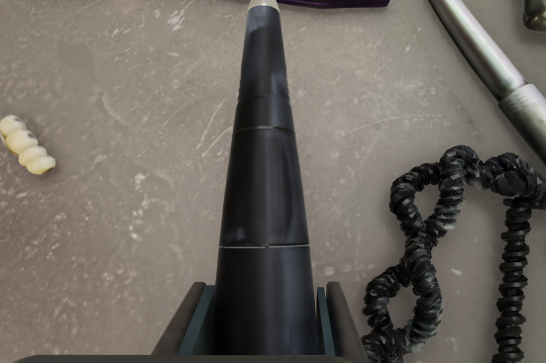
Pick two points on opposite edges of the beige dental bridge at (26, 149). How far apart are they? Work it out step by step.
True span ≈ 3.4 cm
Opposite edges: (1, 119), (46, 172)
Apparent span = √((46 - 1)² + (172 - 119)²) = 70 px
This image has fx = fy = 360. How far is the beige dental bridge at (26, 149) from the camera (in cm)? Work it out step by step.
Depth = focal length × true span / apparent span = 360 × 3.4 / 70 = 17.5 cm
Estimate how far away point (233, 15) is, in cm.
19.4
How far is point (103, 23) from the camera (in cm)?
19.3
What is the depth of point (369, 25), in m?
0.19
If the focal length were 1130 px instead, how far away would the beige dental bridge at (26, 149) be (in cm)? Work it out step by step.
Depth = focal length × true span / apparent span = 1130 × 3.4 / 70 = 54.9 cm
